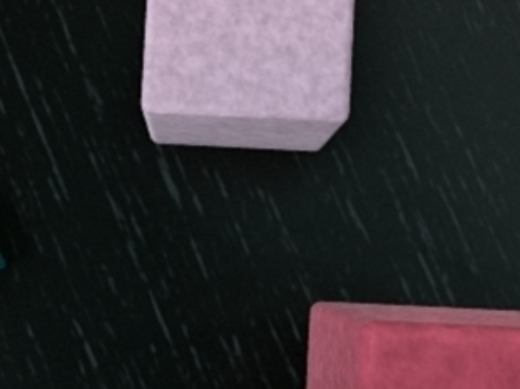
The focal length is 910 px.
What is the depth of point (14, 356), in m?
0.179
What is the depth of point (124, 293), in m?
0.179
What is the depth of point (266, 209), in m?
0.179
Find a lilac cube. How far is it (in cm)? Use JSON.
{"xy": [276, 10], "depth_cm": 14.7}
